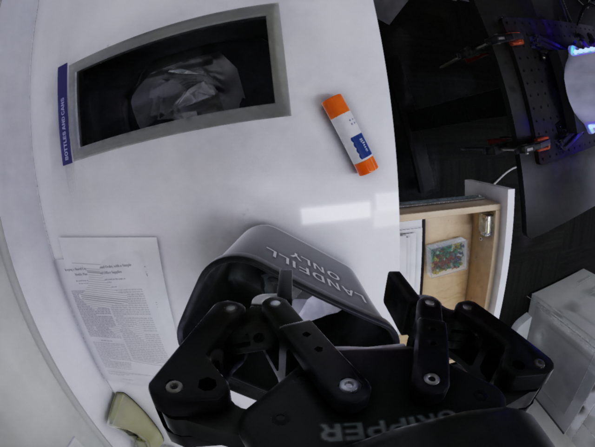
approach-axis distance from the gripper tips to the orange glue stick at (x=362, y=167) = 19 cm
gripper tip distance to the printed sheet at (x=97, y=249) = 41 cm
pre-approach gripper alignment for the orange glue stick at (x=362, y=167) = 5 cm right, then 6 cm up
range to point (x=313, y=302) from gripper tips = 18 cm
point (x=160, y=356) left/right of gripper = left
point (x=203, y=153) lateral offset from jaws = 15 cm left
